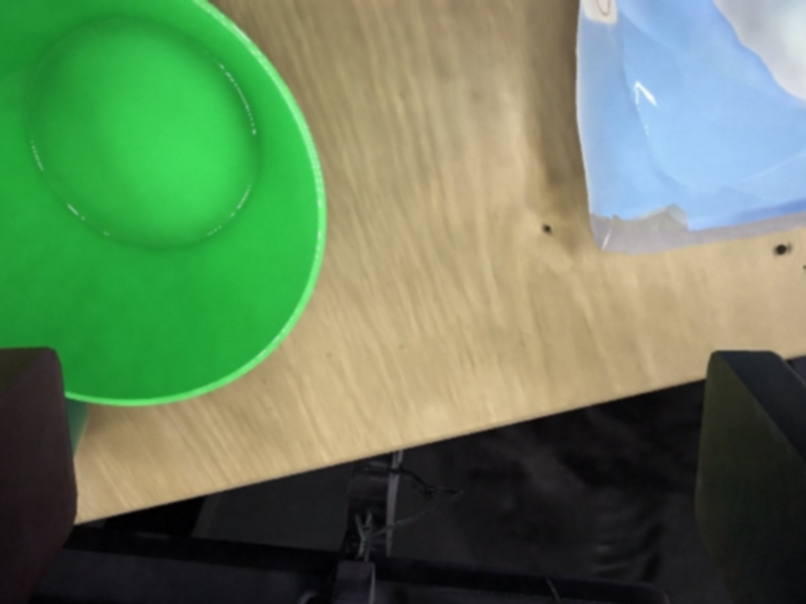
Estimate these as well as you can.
hand-cam up/down offset from the tool axis to the point at 103,37: 30 mm up
the point at 3,53 alignment move from the gripper axis: 141 mm to the left / 25 mm up
the point at 103,37 side relative to gripper (left/right): Left
the point at 103,37 approach depth from the jaw tips: 263 mm
tool tip to the point at 3,53 along axis: 252 mm
